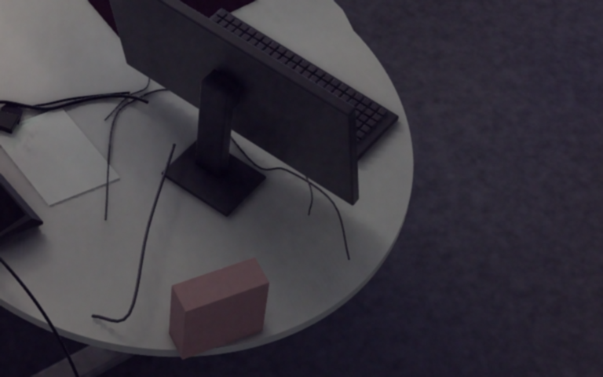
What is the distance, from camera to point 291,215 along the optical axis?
3036 mm

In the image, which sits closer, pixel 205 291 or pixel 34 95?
pixel 205 291

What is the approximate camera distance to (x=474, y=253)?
3.957 m

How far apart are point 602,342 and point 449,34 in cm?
103.1

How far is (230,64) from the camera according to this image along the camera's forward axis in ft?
9.372

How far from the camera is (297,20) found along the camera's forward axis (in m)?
3.356

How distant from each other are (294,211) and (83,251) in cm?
40.3

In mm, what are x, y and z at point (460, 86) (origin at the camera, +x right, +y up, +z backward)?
(424, 271, -4300)

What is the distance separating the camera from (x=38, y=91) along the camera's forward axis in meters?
3.167

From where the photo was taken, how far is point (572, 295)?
3905 millimetres

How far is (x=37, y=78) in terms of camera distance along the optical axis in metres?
3.188

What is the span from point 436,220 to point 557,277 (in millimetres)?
327

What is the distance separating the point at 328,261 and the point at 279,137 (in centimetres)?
24.6

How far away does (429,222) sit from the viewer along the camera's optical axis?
4.003 m

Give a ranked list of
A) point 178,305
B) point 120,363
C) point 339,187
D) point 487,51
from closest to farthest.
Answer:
point 178,305 → point 339,187 → point 120,363 → point 487,51

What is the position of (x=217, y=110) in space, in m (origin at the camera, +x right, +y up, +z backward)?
(-0.151, 0.141, -2.920)

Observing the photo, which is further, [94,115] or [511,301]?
[511,301]

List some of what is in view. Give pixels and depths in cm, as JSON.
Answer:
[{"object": "white paper sheet", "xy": [58, 155], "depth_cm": 306.9}, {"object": "carton", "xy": [232, 301], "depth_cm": 274.0}]
